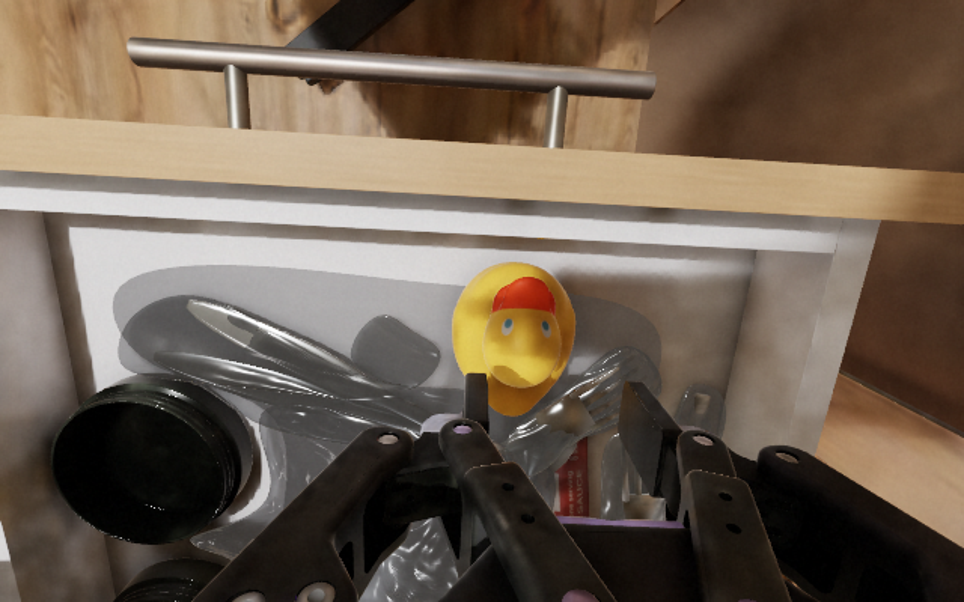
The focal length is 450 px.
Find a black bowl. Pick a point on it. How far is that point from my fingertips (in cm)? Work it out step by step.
Where the fingertips would meet: pixel (551, 398), depth ≈ 16.7 cm
Black bowl: pixel (133, 477), depth ≈ 27.0 cm
Ahead = object depth - fingertip depth = 27.0 - 16.7 = 10.3 cm
Right of the fingertips ≈ -23.4 cm
Down from the fingertips ≈ 7.0 cm
Total distance = √(ahead² + right² + down²) = √(10.3² + (-23.4)² + 7.0²) = 26.5 cm
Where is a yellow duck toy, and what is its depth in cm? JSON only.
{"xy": [500, 330], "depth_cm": 18.8}
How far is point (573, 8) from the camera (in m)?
0.857
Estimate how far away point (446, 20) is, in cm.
85.7
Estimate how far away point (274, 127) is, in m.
0.898
